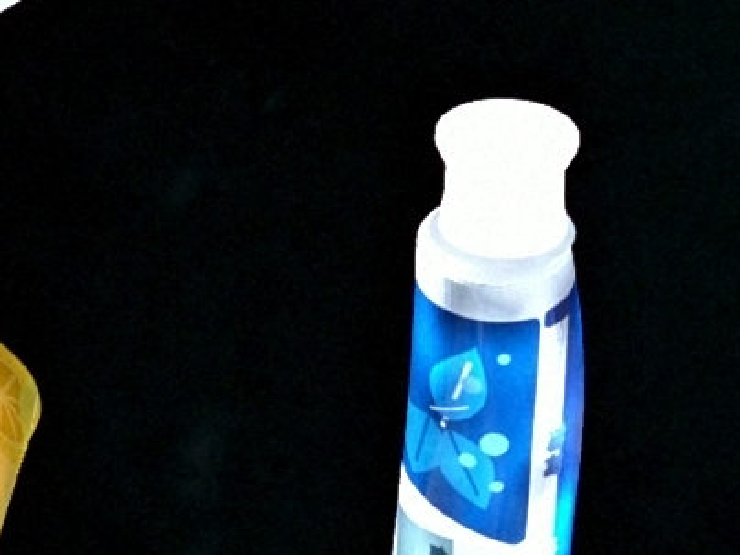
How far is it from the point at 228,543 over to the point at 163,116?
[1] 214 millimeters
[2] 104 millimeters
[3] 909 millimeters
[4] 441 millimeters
[2] 104 millimeters
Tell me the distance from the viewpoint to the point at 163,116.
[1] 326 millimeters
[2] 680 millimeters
[1] 326 millimeters
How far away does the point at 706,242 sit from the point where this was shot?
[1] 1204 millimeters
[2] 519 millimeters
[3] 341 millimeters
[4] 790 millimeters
[3] 341 millimeters
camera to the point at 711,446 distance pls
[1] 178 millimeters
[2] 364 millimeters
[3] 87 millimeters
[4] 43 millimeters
[2] 364 millimeters
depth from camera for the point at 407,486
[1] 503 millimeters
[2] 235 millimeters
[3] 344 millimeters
[3] 344 millimeters
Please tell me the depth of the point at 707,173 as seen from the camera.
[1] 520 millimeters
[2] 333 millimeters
[2] 333 millimeters
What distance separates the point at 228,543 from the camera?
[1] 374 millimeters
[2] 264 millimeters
[1] 374 millimeters
